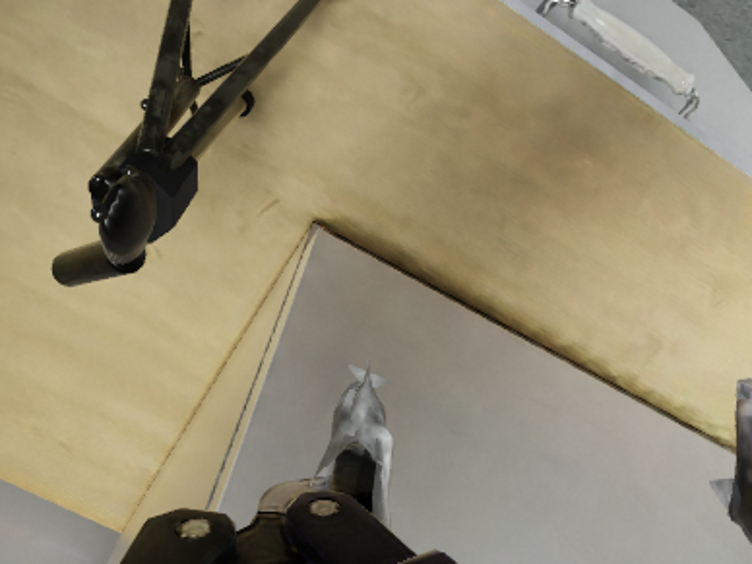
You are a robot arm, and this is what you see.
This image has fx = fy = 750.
Determine whether the gripper is lined up with pixel column 344, row 245 to a tolerance of 3 cm. (yes/no) No.
To center the small black tripod at column 128, row 188 on the gripper's axis, what sideways and vertical motion is required, in cm? Positive means right and up. [-12.9, 3.8]
Is pixel column 518, row 148 or pixel column 347, row 309 nearer my end effector? pixel column 347, row 309
